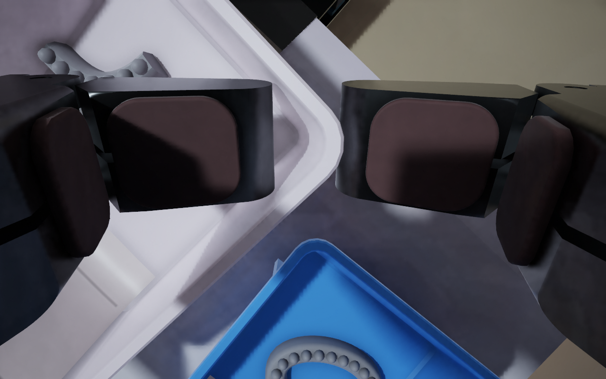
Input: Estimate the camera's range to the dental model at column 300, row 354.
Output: 21.8 cm
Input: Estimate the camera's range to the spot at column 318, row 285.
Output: 22.6 cm
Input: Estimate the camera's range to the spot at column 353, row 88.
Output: 8.9 cm
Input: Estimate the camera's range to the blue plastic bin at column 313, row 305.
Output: 22.7 cm
